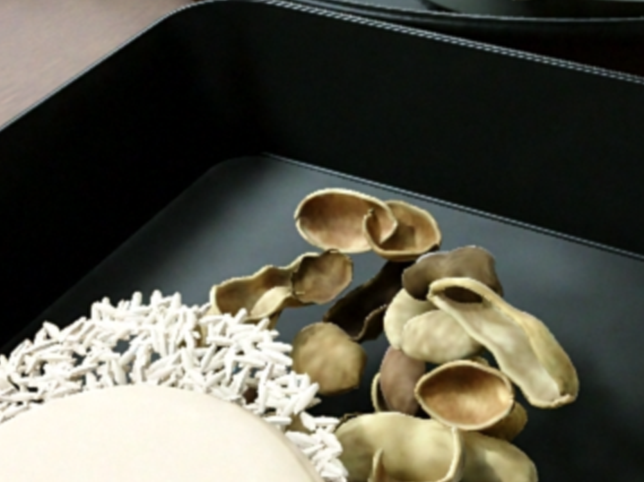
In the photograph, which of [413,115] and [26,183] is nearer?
[26,183]

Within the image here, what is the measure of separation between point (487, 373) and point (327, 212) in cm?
5.5

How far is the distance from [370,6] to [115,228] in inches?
4.09

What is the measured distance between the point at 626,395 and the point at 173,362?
0.10m

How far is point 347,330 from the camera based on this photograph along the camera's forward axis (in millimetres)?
250

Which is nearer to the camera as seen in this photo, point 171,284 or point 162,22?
point 171,284

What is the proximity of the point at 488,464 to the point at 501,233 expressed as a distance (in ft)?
0.33

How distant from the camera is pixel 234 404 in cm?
20.7

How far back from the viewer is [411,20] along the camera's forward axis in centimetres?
35.3

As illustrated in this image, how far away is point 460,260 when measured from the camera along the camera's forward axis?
223mm

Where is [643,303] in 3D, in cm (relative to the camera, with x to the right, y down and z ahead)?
(7.1, 1.4, 27.9)

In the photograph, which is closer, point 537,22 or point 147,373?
point 147,373

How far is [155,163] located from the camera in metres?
0.32

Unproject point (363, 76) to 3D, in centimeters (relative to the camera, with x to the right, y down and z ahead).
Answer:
(1.0, -4.1, 31.3)

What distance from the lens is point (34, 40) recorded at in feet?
1.33

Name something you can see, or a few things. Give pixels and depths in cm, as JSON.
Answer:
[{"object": "white rice", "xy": [54, 386], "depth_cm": 22.7}, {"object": "food waste shells", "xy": [479, 413], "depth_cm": 21.2}]

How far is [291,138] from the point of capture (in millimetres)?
331

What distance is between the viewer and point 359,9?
14.12 inches
